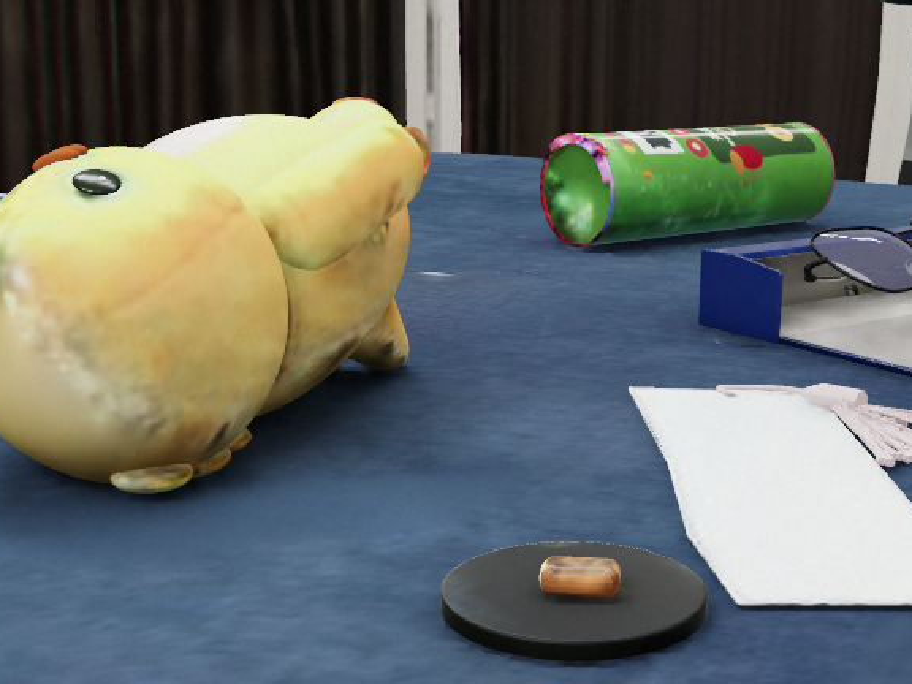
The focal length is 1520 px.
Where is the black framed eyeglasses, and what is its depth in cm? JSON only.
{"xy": [876, 265], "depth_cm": 66.3}
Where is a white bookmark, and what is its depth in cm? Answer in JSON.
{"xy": [805, 505], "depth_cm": 44.8}
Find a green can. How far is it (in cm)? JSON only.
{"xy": [653, 170], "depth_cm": 91.2}
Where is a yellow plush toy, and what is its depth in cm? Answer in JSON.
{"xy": [228, 304], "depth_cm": 44.2}
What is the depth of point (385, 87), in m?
1.472
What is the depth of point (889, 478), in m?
0.475
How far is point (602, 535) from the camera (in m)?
0.425
